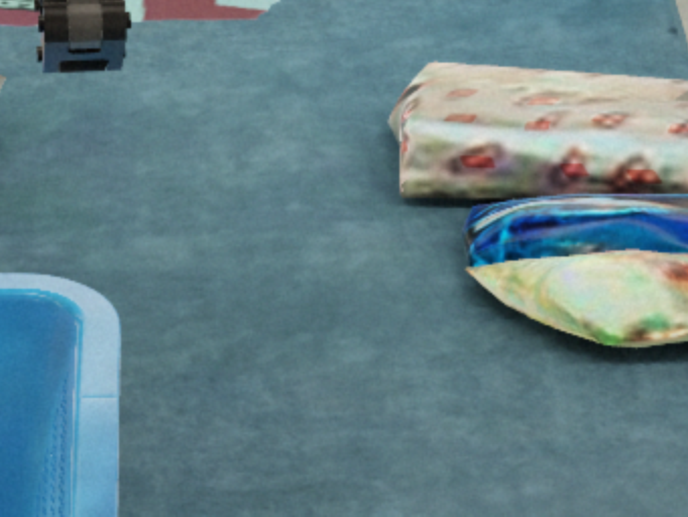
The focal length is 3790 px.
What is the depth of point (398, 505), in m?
1.497
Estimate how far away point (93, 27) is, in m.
1.105
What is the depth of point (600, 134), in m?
1.675
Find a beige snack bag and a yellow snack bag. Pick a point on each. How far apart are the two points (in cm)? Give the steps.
Beige snack bag: at (469, 132), depth ≈ 168.6 cm
Yellow snack bag: at (622, 309), depth ≈ 157.4 cm
Gap in the image plane ≈ 8.9 cm
Depth gap = 168.6 - 157.4 = 11.2 cm
Straight-line distance = √(gap in the image plane² + depth gap²) = √(8.9² + 11.2²) = 14.3 cm
